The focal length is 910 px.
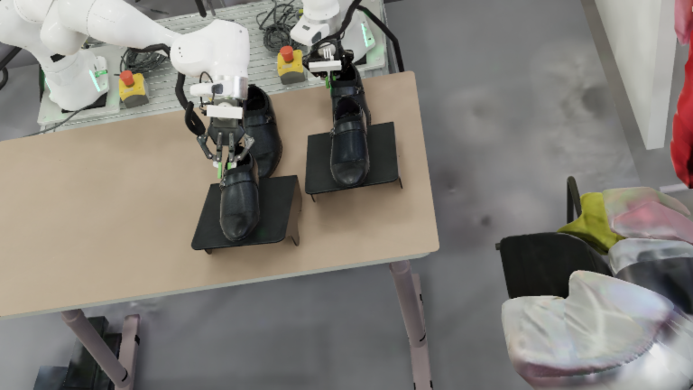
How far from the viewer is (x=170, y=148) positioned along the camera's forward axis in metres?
2.387

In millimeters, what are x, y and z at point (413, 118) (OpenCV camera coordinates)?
(170, -193, 2291)

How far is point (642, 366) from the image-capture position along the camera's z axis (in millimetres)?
2067

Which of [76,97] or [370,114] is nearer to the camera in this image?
[370,114]

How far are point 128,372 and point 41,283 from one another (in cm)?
89.5

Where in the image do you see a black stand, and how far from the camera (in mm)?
[386,166], 2052 mm

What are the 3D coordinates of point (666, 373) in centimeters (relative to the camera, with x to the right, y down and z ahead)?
(73.8, 41.1, 209.0)

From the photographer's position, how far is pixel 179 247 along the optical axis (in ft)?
7.094

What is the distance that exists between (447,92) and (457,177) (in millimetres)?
449

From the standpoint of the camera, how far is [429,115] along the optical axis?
3537mm

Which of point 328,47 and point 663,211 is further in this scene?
point 663,211

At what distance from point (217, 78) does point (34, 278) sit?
2.217 ft

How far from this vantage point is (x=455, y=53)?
3734 mm

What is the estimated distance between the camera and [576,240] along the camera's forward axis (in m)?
2.442

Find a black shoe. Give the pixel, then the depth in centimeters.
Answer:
[235, 181], 200.0 centimeters

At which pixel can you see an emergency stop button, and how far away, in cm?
[289,67], 261.6 cm

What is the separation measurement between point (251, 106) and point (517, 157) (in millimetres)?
1297

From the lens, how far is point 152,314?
3168 millimetres

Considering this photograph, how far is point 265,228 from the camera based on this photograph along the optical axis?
1.996 m

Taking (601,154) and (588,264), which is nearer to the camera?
(588,264)
